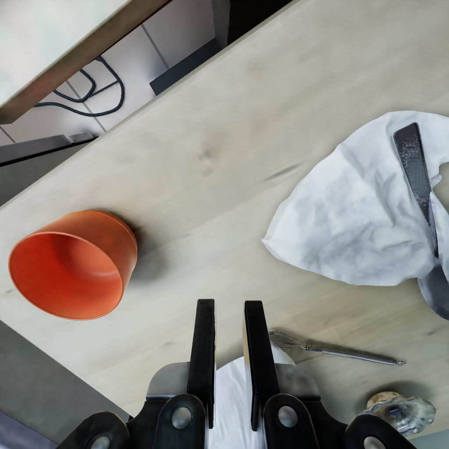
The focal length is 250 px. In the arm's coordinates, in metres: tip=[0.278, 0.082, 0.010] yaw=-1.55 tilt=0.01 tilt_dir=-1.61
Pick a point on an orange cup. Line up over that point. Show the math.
Orange cup: at (93, 276)
Where the gripper would land: (226, 217)
Error right in the image ≈ -0.115 m
Error up in the image ≈ -0.053 m
Image right, in the arm's axes = (cos(yaw), sin(yaw)) = (cos(-1.55), sin(-1.55)) = (0.021, -1.000)
Image up, in the arm's axes = (-sin(yaw), cos(yaw)) = (1.000, 0.021)
Move = error right × image right + error up × image up = -0.115 × (0.021, -1.000) + (-0.053) × (1.000, 0.021) = (-0.055, 0.114) m
Target = tip + move = (0.278, 0.082) + (-0.055, 0.114) = (0.223, 0.196) m
Length of the move = √((-0.055)² + 0.114²) = 0.127 m
Lined up already (within 0.02 m)? 0.127 ≥ 0.02, so no
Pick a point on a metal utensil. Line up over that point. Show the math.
Metal utensil: at (365, 357)
Where the gripper would land: (226, 217)
Error right in the image ≈ 0.151 m
Error up in the image ≈ -0.163 m
Image right, in the arm's axes = (cos(yaw), sin(yaw)) = (cos(-1.55), sin(-1.55)) = (0.021, -1.000)
Image up, in the arm's axes = (-sin(yaw), cos(yaw)) = (1.000, 0.021)
Move = error right × image right + error up × image up = 0.151 × (0.021, -1.000) + (-0.163) × (1.000, 0.021) = (-0.160, -0.154) m
Target = tip + move = (0.278, 0.082) + (-0.160, -0.154) = (0.118, -0.072) m
Length of the move = √((-0.160)² + (-0.154)²) = 0.222 m
Lined up already (within 0.02 m)? 0.222 ≥ 0.02, so no
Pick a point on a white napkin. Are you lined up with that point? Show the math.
White napkin: at (384, 240)
Where the gripper would land: (226, 217)
Error right in the image ≈ 0.130 m
Error up in the image ≈ -0.018 m
Image right, in the arm's axes = (cos(yaw), sin(yaw)) = (cos(-1.55), sin(-1.55)) = (0.021, -1.000)
Image up, in the arm's axes = (-sin(yaw), cos(yaw)) = (1.000, 0.021)
Move = error right × image right + error up × image up = 0.130 × (0.021, -1.000) + (-0.018) × (1.000, 0.021) = (-0.015, -0.130) m
Target = tip + move = (0.278, 0.082) + (-0.015, -0.130) = (0.263, -0.048) m
Length of the move = √((-0.015)² + (-0.130)²) = 0.131 m
Lined up (within 0.02 m)? 0.131 ≥ 0.02, so no
